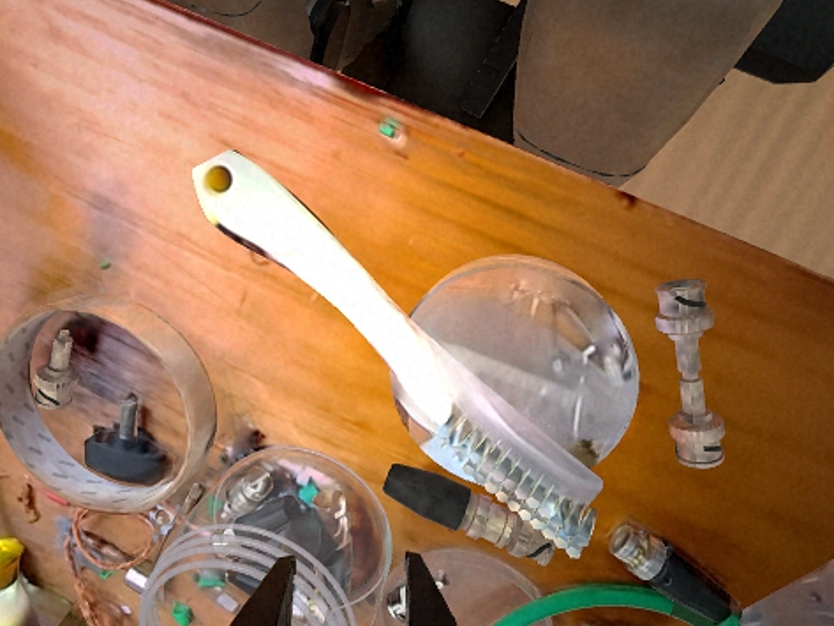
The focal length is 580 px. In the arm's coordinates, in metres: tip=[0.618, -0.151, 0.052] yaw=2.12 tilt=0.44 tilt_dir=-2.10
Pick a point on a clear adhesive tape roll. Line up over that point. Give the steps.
Clear adhesive tape roll: at (18, 390)
Spot straight below the gripper: (418, 391)
Gap right in the image ≈ -0.156 m
Gap up in the image ≈ -0.014 m
Image right, in the arm's axes = (cos(yaw), sin(yaw)) = (cos(2.12), sin(2.12)) = (-0.522, 0.853)
Image up, in the arm's axes = (-sin(yaw), cos(yaw)) = (-0.853, -0.522)
Move = gap right × image right + gap up × image up = -0.156 × (-0.522, 0.853) + (-0.014) × (-0.853, -0.522) = (0.093, -0.126) m
New position = tip + move = (0.618, -0.151) + (0.093, -0.126) = (0.711, -0.277) m
Length of the move = √(0.093² + (-0.126)²) = 0.157 m
Lined up to begin with (within 0.02 m)? 0.157 ≥ 0.02, so no
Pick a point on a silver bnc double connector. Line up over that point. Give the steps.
Silver bnc double connector: at (692, 429)
Spot straight below the gripper: (418, 391)
Gap right in the image ≈ 0.082 m
Gap up in the image ≈ 0.000 m
Image right, in the arm's axes = (cos(yaw), sin(yaw)) = (cos(2.12), sin(2.12)) = (-0.522, 0.853)
Image up, in the arm's axes = (-sin(yaw), cos(yaw)) = (-0.853, -0.522)
Move = gap right × image right + gap up × image up = 0.082 × (-0.522, 0.853) + 0.000 × (-0.853, -0.522) = (-0.043, 0.070) m
New position = tip + move = (0.618, -0.151) + (-0.043, 0.070) = (0.575, -0.081) m
Length of the move = √((-0.043)² + 0.070²) = 0.082 m
Lined up to begin with (within 0.02 m)? 0.082 ≥ 0.02, so no
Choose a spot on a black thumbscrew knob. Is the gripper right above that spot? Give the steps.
Black thumbscrew knob: at (147, 464)
Spot straight below the gripper: (418, 391)
Gap right in the image ≈ -0.101 m
Gap up in the image ≈ -0.037 m
Image right, in the arm's axes = (cos(yaw), sin(yaw)) = (cos(2.12), sin(2.12)) = (-0.522, 0.853)
Image up, in the arm's axes = (-sin(yaw), cos(yaw)) = (-0.853, -0.522)
Move = gap right × image right + gap up × image up = -0.101 × (-0.522, 0.853) + (-0.037) × (-0.853, -0.522) = (0.084, -0.067) m
New position = tip + move = (0.618, -0.151) + (0.084, -0.067) = (0.702, -0.218) m
Length of the move = √(0.084² + (-0.067)²) = 0.107 m
Lined up (within 0.02 m)? 0.107 ≥ 0.02, so no
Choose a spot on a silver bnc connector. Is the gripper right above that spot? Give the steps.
Silver bnc connector: at (52, 387)
Spot straight below the gripper: (418, 391)
Gap right in the image ≈ -0.135 m
Gap up in the image ≈ -0.008 m
Image right, in the arm's axes = (cos(yaw), sin(yaw)) = (cos(2.12), sin(2.12)) = (-0.522, 0.853)
Image up, in the arm's axes = (-sin(yaw), cos(yaw)) = (-0.853, -0.522)
Move = gap right × image right + gap up × image up = -0.135 × (-0.522, 0.853) + (-0.008) × (-0.853, -0.522) = (0.077, -0.111) m
New position = tip + move = (0.618, -0.151) + (0.077, -0.111) = (0.695, -0.262) m
Length of the move = √(0.077² + (-0.111)²) = 0.135 m
Lined up (within 0.02 m)? 0.135 ≥ 0.02, so no
